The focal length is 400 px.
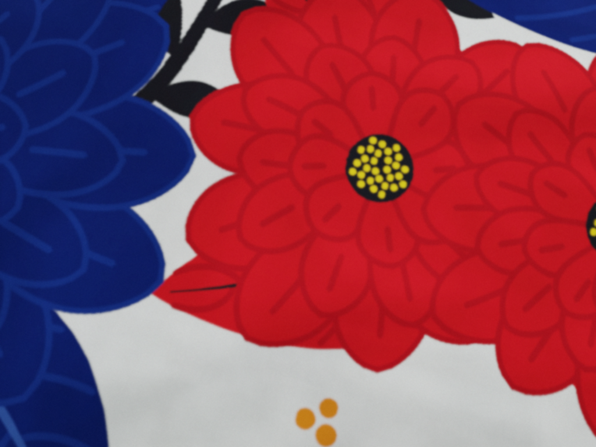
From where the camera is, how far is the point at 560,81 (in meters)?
0.198

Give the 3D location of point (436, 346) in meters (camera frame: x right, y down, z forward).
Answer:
(0.063, 0.056, 0.181)

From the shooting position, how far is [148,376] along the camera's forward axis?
0.173 m

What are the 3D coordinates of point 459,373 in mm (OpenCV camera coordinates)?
(73, 68, 180)

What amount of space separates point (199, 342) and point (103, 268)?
5.4 cm

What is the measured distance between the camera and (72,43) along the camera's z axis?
0.188 m

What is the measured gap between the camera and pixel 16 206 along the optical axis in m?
0.177

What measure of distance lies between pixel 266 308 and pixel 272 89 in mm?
103

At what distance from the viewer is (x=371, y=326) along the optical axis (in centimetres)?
18.0

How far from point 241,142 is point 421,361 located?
5.14 inches

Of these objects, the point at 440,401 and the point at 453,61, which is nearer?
the point at 440,401

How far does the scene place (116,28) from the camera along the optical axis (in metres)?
0.190

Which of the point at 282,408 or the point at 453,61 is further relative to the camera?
the point at 453,61

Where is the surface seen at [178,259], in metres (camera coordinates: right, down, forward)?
(-0.054, 0.016, 0.180)

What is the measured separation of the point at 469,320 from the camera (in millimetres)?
183

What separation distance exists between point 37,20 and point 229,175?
0.119 metres

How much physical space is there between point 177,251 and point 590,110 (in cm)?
21.2

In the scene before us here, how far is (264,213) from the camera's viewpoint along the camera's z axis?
0.606 ft

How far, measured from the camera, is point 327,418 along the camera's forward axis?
174 millimetres

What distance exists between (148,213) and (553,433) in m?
0.206
